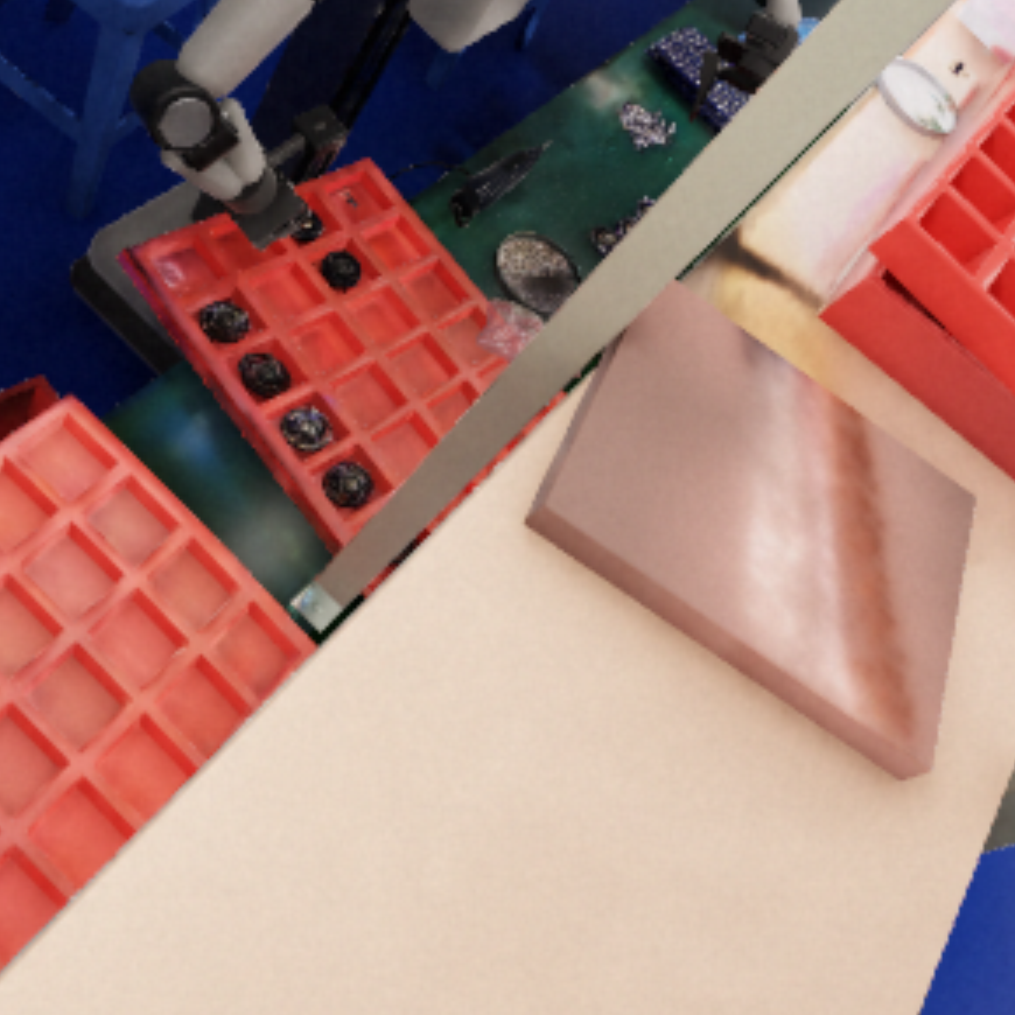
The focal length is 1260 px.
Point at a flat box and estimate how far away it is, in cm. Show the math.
Location: (684, 400)
Opposite edges: (584, 392), (951, 642)
Size in pixels = sqrt((951 - 584)^2 + (642 - 392)^2) = 444 px
Physical size: about 30.3 cm
Distance = focal length * physical size / size in pixels = 1260 * 30.3 / 444 = 86.0 cm
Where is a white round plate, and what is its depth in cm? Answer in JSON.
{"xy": [929, 110], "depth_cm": 124.6}
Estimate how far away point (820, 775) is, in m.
0.78
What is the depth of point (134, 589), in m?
1.12
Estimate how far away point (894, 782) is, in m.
0.81
